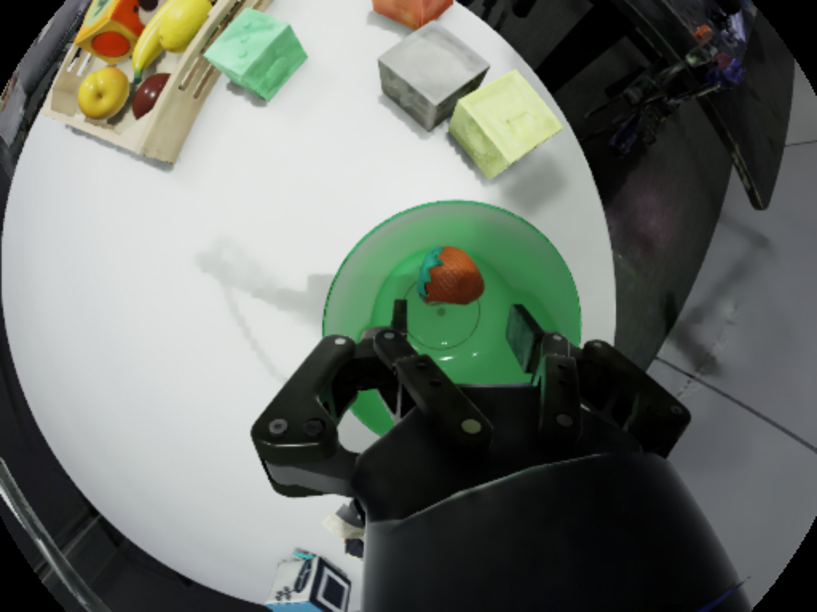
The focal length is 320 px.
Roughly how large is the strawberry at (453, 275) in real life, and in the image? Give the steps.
Actual size ≈ 4.4 cm
Opposite edges: (418, 275), (481, 275)
Apparent size = 481 - 418 = 63 px
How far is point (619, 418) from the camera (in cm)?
10.2
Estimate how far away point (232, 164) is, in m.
0.224
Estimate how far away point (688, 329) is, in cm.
94.5
